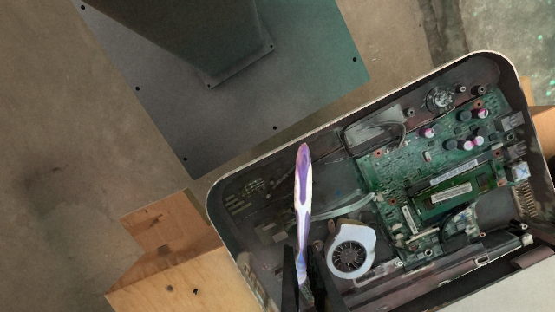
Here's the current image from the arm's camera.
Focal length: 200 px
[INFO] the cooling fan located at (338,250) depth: 0.187 m
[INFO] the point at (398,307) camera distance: 0.195 m
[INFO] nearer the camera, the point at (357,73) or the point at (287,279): the point at (287,279)
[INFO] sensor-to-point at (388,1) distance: 0.795 m
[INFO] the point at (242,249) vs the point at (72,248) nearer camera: the point at (242,249)
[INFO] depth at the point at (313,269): 0.125 m
